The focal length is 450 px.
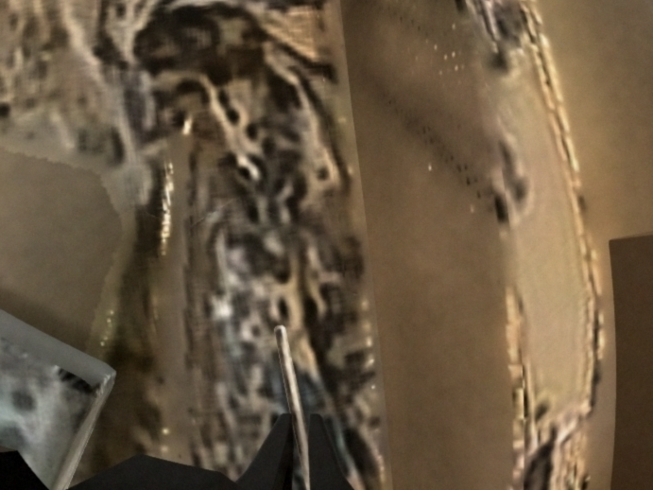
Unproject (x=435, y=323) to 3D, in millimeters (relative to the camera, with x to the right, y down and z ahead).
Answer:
(26, 19, 107)

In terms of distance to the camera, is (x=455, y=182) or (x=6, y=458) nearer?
(x=6, y=458)

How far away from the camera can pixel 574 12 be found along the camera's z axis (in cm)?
8.8

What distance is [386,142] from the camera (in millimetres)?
124

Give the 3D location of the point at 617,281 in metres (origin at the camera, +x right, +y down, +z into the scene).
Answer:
(0.062, 0.009, 0.083)

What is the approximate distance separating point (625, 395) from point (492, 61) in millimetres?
77

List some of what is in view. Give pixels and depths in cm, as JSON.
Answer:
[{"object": "stray brush", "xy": [283, 353], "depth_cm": 13.2}]

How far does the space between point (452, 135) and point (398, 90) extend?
0.029 metres

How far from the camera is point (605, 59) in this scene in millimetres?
90

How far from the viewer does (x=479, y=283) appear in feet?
0.286

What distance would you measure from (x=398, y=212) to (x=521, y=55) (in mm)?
54

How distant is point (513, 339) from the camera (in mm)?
78

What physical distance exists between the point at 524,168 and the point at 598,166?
0.023 m

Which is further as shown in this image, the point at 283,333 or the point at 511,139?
the point at 283,333

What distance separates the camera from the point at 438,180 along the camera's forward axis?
3.90 inches

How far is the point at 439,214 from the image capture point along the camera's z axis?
0.100m

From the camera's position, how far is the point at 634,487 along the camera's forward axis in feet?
0.248
